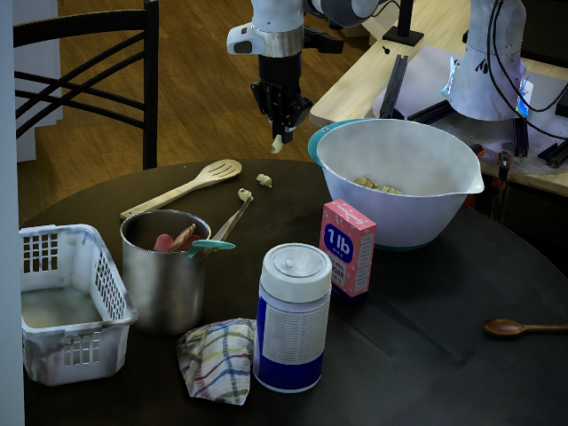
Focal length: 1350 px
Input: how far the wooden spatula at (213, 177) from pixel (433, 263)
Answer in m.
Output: 0.47 metres
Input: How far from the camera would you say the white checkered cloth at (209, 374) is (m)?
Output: 2.08 metres
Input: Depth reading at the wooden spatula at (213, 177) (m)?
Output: 2.62 metres
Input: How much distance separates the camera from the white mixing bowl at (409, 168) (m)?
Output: 2.56 metres
